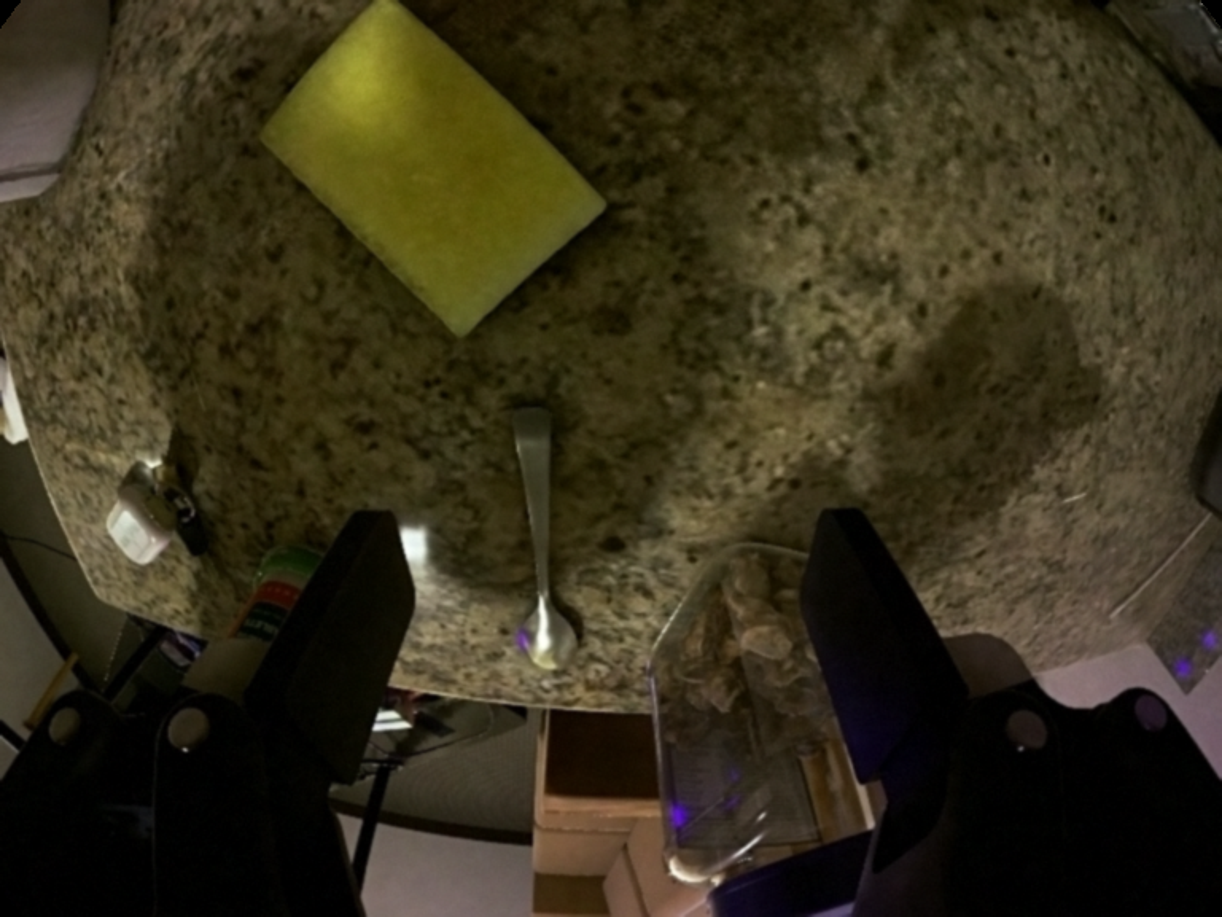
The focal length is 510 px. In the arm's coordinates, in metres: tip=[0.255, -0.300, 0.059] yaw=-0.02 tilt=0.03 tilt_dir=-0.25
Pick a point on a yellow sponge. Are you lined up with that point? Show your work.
Yellow sponge: pixel (406, 155)
Going straight down, the gripper lands at: (602, 329)
Offset right in the image: about -0.064 m
Offset up in the image: about 0.070 m
Image right, in the arm's axes = (cos(yaw), sin(yaw)) = (cos(-0.02), sin(-0.02)) = (1.000, -0.020)
Image up, in the arm's axes = (-sin(yaw), cos(yaw)) = (0.020, 1.000)
Move = offset right * image right + offset up * image up = -0.064 * (1.000, -0.020) + 0.070 * (0.020, 1.000) = (-0.063, 0.071) m
New position = tip + move = (0.255, -0.300) + (-0.063, 0.071) = (0.192, -0.229) m
Distance to move = sqrt((-0.063)^2 + 0.071^2) = 0.095 m
Lined up (within 0.02 m)? 0.095 >= 0.02, so no
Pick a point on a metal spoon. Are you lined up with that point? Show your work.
Metal spoon: pixel (552, 645)
Going straight down, the gripper lands at: (602, 329)
Offset right in the image: about -0.029 m
Offset up in the image: about -0.164 m
Image right, in the arm's axes = (cos(yaw), sin(yaw)) = (cos(-0.02), sin(-0.02)) = (1.000, -0.020)
Image up, in the arm's axes = (-sin(yaw), cos(yaw)) = (0.020, 1.000)
Move = offset right * image right + offset up * image up = -0.029 * (1.000, -0.020) + (-0.164) * (0.020, 1.000) = (-0.032, -0.163) m
New position = tip + move = (0.255, -0.300) + (-0.032, -0.163) = (0.223, -0.463) m
Distance to move = sqrt((-0.032)^2 + (-0.163)^2) = 0.166 m
Lined up (within 0.02 m)? 0.166 >= 0.02, so no
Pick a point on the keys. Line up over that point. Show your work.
Keys: pixel (171, 481)
Going straight down, the gripper lands at: (602, 329)
Offset right in the image: about -0.245 m
Offset up in the image: about -0.066 m
Image right, in the arm's axes = (cos(yaw), sin(yaw)) = (cos(-0.02), sin(-0.02)) = (1.000, -0.020)
Image up, in the arm's axes = (-sin(yaw), cos(yaw)) = (0.020, 1.000)
Move = offset right * image right + offset up * image up = -0.245 * (1.000, -0.020) + (-0.066) * (0.020, 1.000) = (-0.246, -0.061) m
New position = tip + move = (0.255, -0.300) + (-0.246, -0.061) = (0.009, -0.361) m
Distance to move = sqrt((-0.246)^2 + (-0.061)^2) = 0.253 m
Lined up already (within 0.02 m)? 0.253 >= 0.02, so no
